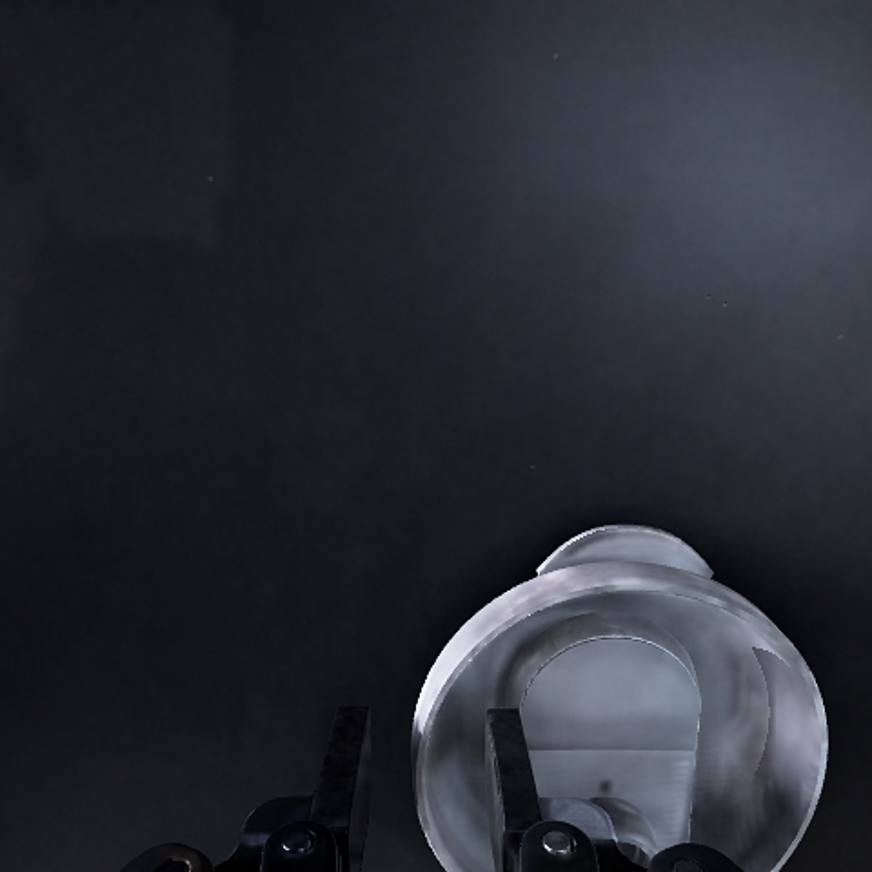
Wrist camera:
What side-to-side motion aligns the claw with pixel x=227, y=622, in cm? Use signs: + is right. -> -4.5
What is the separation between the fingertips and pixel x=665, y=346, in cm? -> 10.0
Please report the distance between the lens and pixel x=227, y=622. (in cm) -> 17.1
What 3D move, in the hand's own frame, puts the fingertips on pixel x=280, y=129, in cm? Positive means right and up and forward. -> [-2.9, 12.8, 1.1]
